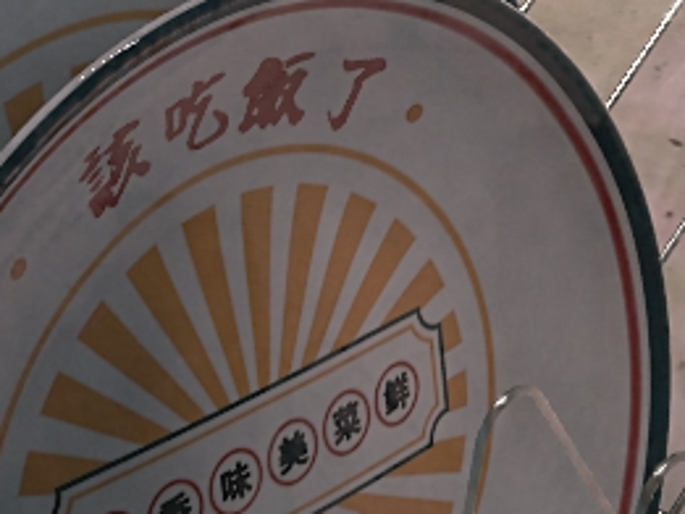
the surface at [143, 473] compared to the surface at [639, 95], nearer: the surface at [143, 473]
viewer distance to the surface at [345, 378]: 36.9 cm
the surface at [639, 19] or the surface at [253, 6] in front: the surface at [253, 6]
distance camera to the surface at [156, 24]: 30.7 cm
Distance (the surface at [156, 24], the surface at [639, 19]): 22.8 cm
the surface at [232, 352] distance from viewpoint: 34.9 cm
